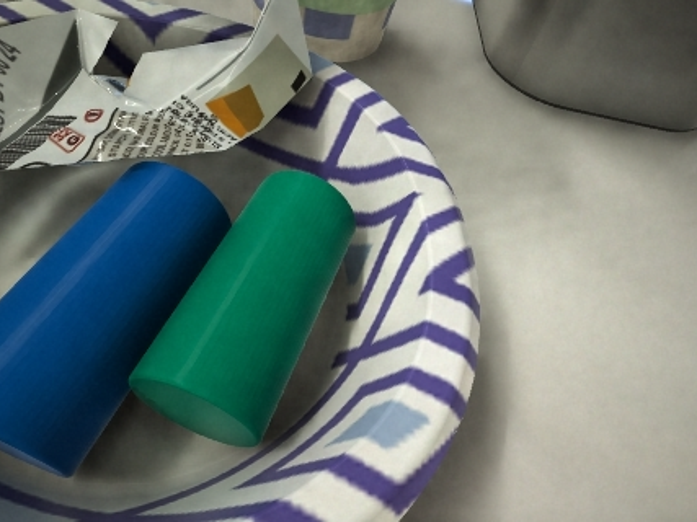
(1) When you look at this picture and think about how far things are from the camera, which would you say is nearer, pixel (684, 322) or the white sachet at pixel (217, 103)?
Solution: The white sachet at pixel (217, 103).
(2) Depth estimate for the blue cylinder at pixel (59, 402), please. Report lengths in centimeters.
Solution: Around 7.6 centimeters.
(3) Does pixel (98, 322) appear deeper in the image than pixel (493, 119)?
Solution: No.
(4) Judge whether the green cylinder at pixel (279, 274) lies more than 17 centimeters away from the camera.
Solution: No.
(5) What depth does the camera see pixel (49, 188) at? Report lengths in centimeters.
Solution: Around 13.2 centimeters.
